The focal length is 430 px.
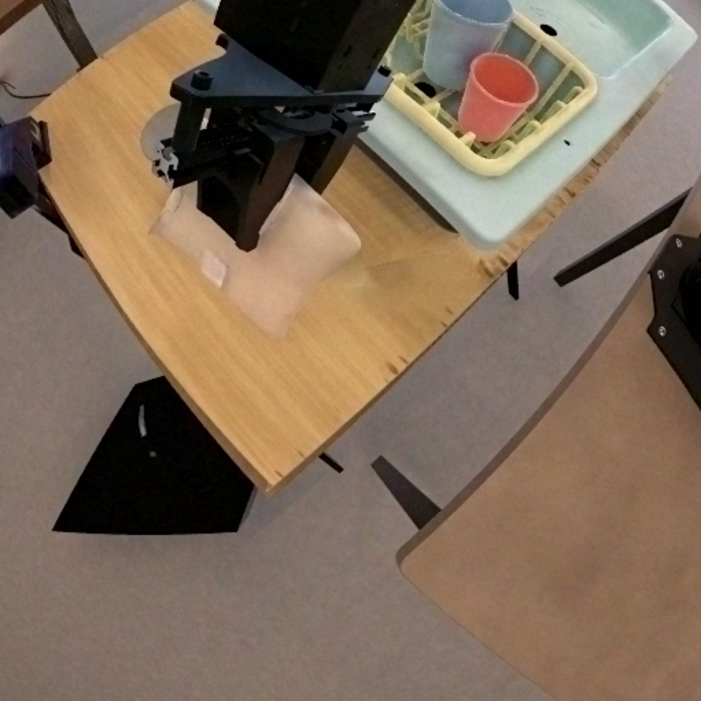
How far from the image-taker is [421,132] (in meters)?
0.191

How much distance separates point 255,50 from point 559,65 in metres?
0.222

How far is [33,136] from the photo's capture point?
0.239 metres

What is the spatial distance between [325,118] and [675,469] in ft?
1.284

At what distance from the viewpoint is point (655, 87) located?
0.700 feet

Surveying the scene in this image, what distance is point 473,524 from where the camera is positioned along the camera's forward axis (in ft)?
0.918

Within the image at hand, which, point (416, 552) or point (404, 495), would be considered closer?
point (416, 552)

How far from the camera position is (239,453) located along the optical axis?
260 millimetres

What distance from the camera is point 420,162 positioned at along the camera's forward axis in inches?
7.43

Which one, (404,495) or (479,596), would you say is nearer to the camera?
(479,596)

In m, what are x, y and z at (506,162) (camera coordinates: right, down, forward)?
(0.077, -0.091, 0.184)

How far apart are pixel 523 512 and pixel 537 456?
0.142ft

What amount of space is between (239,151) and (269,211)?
0.100ft

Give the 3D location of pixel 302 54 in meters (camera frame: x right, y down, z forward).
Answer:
(-0.013, -0.080, 0.095)

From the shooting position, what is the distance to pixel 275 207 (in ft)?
0.444

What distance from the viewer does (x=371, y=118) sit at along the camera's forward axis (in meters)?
0.157

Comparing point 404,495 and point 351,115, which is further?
point 404,495
